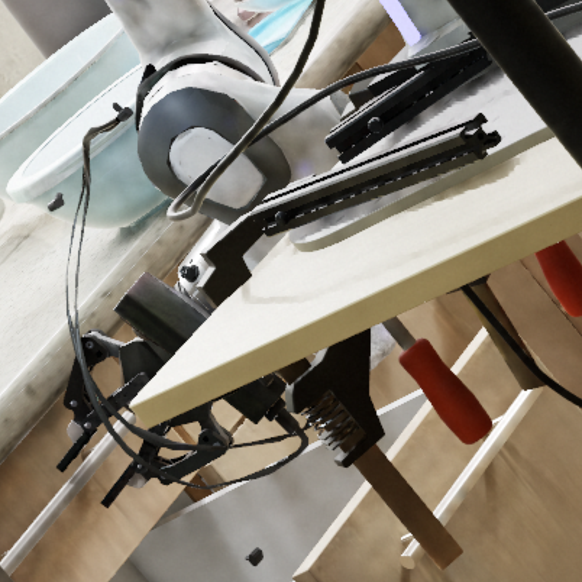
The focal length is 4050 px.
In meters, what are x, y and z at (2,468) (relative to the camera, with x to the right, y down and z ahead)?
(-0.216, 0.133, 3.031)

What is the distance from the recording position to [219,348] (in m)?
2.380

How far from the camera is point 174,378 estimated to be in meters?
2.397

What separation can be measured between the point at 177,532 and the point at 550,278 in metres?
0.662

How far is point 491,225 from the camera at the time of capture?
7.066ft

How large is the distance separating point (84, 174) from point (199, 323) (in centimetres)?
20.2

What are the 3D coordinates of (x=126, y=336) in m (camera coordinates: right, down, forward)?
(-0.128, 0.035, 3.152)

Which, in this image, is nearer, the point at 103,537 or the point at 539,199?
the point at 539,199

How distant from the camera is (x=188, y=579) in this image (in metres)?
3.200

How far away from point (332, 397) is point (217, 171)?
0.866ft

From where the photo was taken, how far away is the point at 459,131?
2.232 m

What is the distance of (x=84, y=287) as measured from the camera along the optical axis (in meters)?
3.156

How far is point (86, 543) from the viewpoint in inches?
120.33

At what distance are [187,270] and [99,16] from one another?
30.09 inches

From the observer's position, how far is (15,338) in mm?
3181

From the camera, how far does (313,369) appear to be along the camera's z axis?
8.204 feet

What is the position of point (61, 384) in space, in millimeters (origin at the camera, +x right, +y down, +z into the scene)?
(-173, 70, 3052)

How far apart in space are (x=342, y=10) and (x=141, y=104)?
501 mm

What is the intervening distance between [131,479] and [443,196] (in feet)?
2.526
